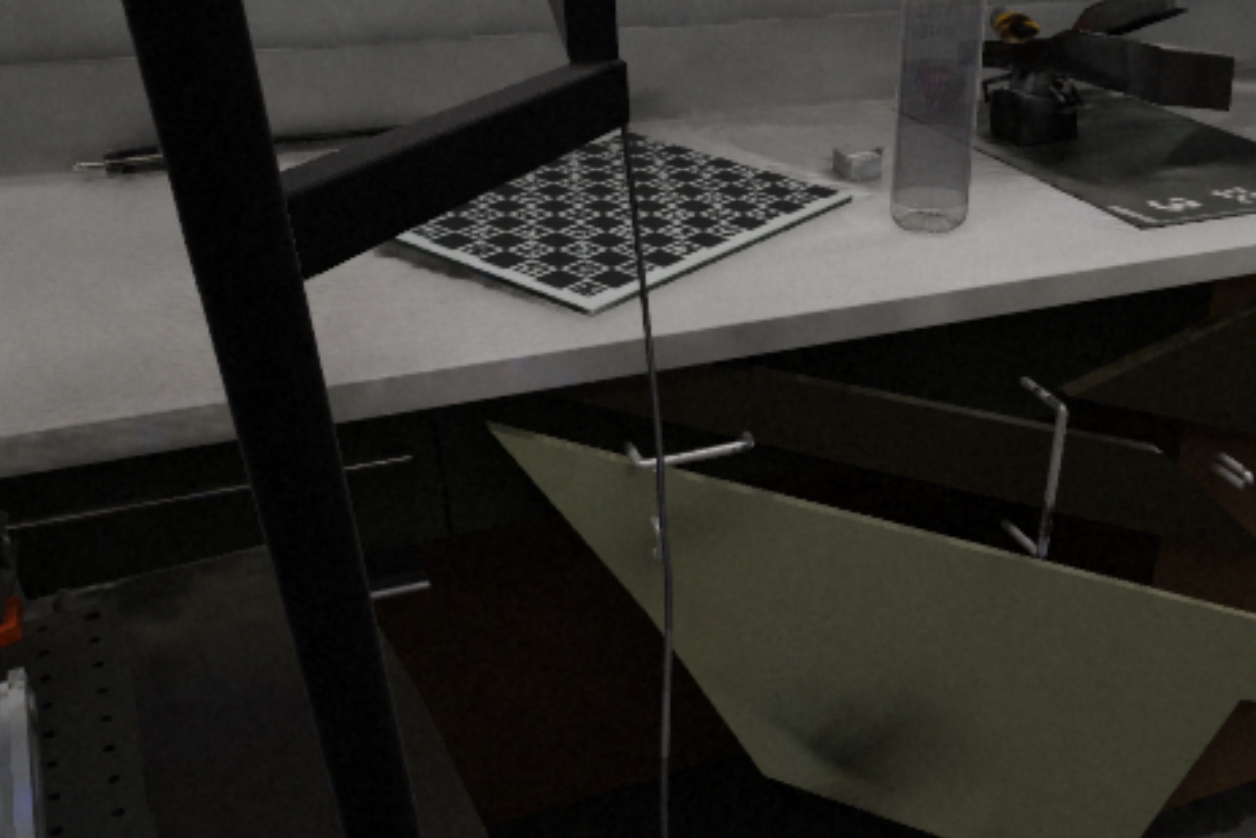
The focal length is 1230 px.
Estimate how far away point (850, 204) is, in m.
1.195
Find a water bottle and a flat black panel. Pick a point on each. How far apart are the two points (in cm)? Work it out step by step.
Water bottle: pixel (937, 128), depth ~ 106.5 cm
Flat black panel: pixel (1140, 164), depth ~ 132.1 cm
Gap across the image ~ 25.3 cm
Depth gap = 132.1 - 106.5 = 25.6 cm
Straight-line distance = sqrt(gap across the image**2 + depth gap**2) = sqrt(25.3**2 + 25.6**2) = 36.0 cm
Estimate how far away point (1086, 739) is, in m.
1.406
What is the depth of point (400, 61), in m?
1.317
